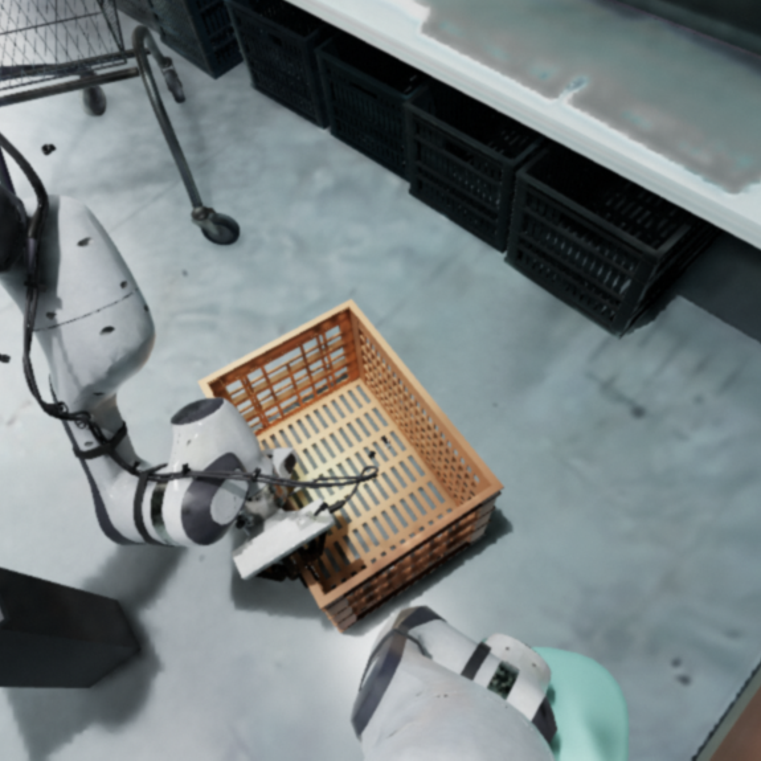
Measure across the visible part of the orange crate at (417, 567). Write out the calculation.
Actual size ≈ 51.1 cm
Edges: (293, 329), (426, 574)
Apparent size = √((426 - 293)² + (574 - 329)²) = 279 px
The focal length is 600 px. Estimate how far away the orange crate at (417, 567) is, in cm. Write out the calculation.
Distance = focal length · actual size / apparent size = 600 · 51.1 / 279 = 109.9 cm
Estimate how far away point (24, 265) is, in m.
0.535
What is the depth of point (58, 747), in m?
1.102
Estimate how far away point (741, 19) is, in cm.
126.2
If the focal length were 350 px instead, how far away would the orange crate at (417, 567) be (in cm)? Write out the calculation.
Distance = focal length · actual size / apparent size = 350 · 51.1 / 279 = 64.1 cm
